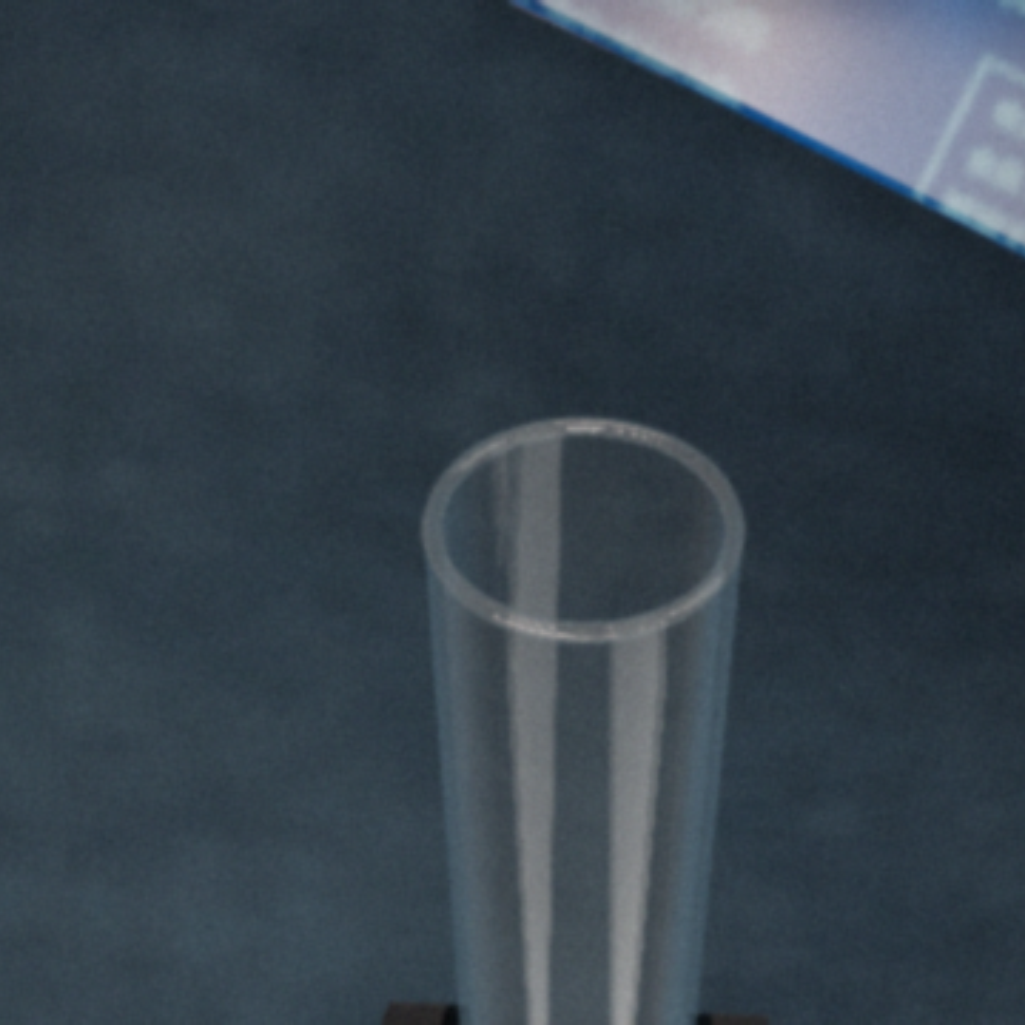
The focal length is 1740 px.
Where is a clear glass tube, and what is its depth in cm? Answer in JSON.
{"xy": [568, 624], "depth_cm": 10.2}
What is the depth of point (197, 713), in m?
0.26
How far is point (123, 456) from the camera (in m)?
0.25
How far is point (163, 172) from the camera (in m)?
0.24
